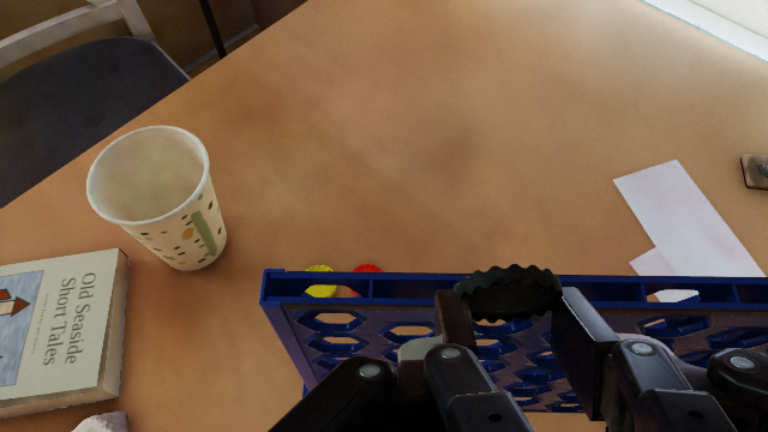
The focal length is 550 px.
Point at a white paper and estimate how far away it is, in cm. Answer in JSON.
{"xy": [654, 203], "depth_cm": 50.9}
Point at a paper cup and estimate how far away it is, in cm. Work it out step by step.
Position in the image: (162, 162)
Edge pixels: (106, 146), (225, 230)
Size in the image = √((225 - 106)² + (230 - 146)²) = 146 px
Real size ≈ 11.4 cm
Distance = focal length × real size / size in the image = 550 × 11.4 / 146 = 42.9 cm
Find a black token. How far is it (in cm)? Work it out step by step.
Position in the image: (525, 285)
Edge pixels: (459, 297), (562, 289)
Size in the image = √((562 - 459)² + (297 - 289)²) = 103 px
Real size ≈ 2.9 cm
Distance = focal length × real size / size in the image = 550 × 2.9 / 103 = 15.5 cm
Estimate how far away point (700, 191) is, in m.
0.516
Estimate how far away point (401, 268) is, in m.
0.482
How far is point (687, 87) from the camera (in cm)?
58.5
